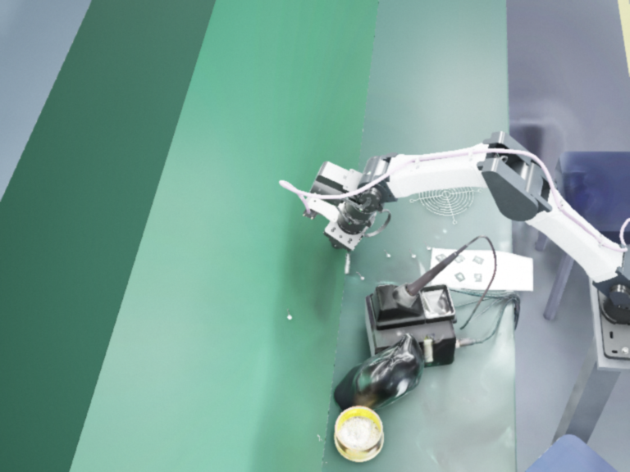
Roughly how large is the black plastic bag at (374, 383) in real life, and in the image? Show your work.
True span ≈ 18.0 cm
Edge pixels: (338, 407), (422, 353)
Span in the image = √((422 − 338)² + (407 − 353)²) = 100 px
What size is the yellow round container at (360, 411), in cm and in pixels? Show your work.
True span ≈ 9.2 cm
Edge pixels: (359, 406), (359, 461)
Span in the image = 461 − 406 = 55 px
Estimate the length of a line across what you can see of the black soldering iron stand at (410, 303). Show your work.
True span ≈ 14.5 cm
Edge pixels: (371, 309), (451, 297)
Span in the image = √((451 − 371)² + (309 − 297)²) = 81 px
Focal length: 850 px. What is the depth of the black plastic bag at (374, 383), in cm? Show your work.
Distance from the camera = focal length × true span ÷ span in the image = 850 × 18.0 ÷ 100 = 153.0 cm
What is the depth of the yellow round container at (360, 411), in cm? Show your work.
Distance from the camera = focal length × true span ÷ span in the image = 850 × 9.2 ÷ 55 = 142.2 cm
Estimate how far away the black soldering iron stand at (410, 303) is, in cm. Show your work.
Distance from the camera = focal length × true span ÷ span in the image = 850 × 14.5 ÷ 81 = 152.2 cm
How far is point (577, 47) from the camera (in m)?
3.17
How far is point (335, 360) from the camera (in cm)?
156.9
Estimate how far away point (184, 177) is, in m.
1.87
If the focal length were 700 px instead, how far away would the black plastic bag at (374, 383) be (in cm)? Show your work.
Distance from the camera = focal length × true span ÷ span in the image = 700 × 18.0 ÷ 100 = 126.0 cm
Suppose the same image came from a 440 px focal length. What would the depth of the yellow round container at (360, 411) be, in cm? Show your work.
Distance from the camera = focal length × true span ÷ span in the image = 440 × 9.2 ÷ 55 = 73.6 cm
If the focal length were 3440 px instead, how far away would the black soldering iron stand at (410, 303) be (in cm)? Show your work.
Distance from the camera = focal length × true span ÷ span in the image = 3440 × 14.5 ÷ 81 = 615.8 cm
